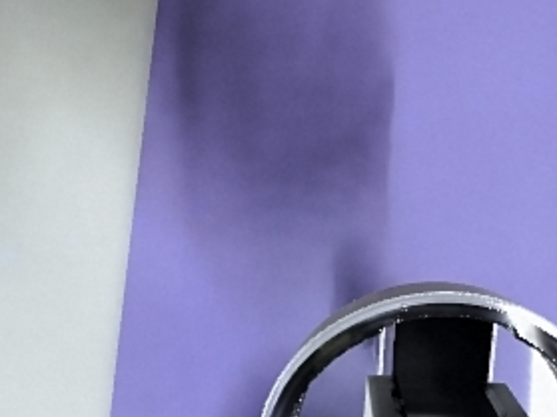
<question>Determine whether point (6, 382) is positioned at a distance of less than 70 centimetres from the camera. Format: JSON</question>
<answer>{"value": true}</answer>
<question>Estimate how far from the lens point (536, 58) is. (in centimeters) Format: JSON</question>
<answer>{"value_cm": 27.2}</answer>
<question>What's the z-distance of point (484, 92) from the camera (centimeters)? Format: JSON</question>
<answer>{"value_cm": 27.6}</answer>
